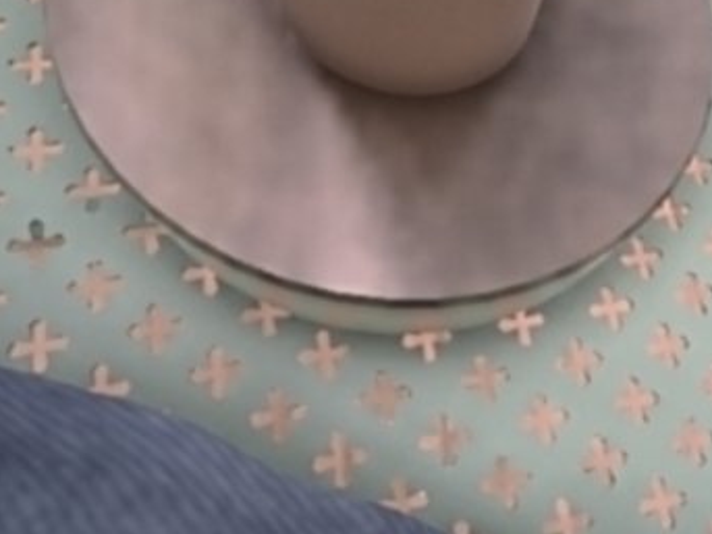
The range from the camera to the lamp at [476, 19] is 7 cm.
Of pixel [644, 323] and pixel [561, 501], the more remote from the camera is pixel [561, 501].
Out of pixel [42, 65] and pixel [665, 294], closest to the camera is pixel [665, 294].
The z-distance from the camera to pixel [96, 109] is 8 cm.
